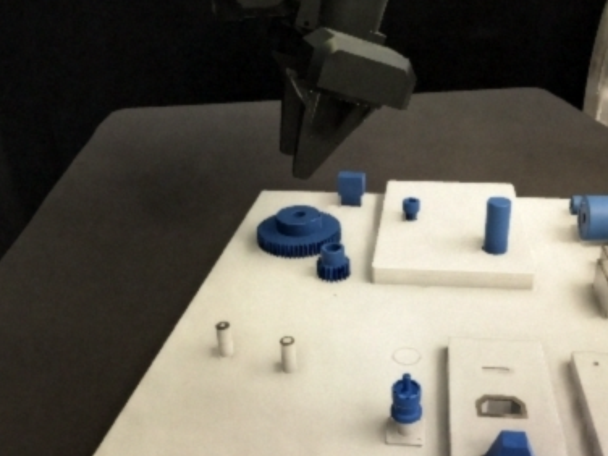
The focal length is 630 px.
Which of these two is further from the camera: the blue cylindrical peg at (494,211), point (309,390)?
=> The blue cylindrical peg at (494,211)
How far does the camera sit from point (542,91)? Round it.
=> 34 inches
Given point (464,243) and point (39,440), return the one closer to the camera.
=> Point (39,440)
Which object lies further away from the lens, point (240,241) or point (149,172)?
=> Point (149,172)
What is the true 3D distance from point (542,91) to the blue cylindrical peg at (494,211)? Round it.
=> 21 inches
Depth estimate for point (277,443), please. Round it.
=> 12 inches
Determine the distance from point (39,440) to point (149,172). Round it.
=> 14 inches
